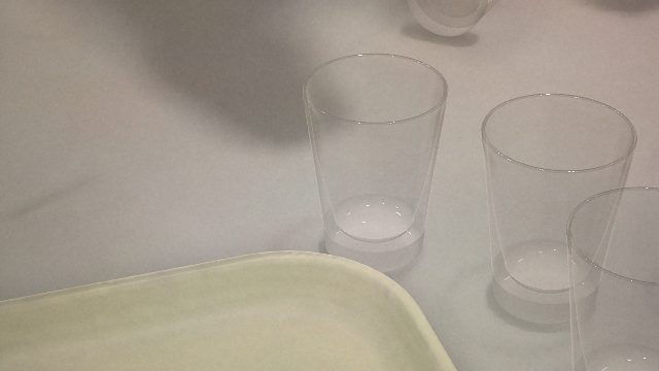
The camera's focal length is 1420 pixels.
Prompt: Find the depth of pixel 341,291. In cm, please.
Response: 31.9 centimetres.

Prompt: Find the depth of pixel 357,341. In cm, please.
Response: 31.1 centimetres.

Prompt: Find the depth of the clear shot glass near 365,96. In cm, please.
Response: 33.9 centimetres.

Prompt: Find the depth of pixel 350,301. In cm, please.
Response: 31.7 centimetres.

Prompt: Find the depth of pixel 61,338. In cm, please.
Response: 31.0 centimetres.

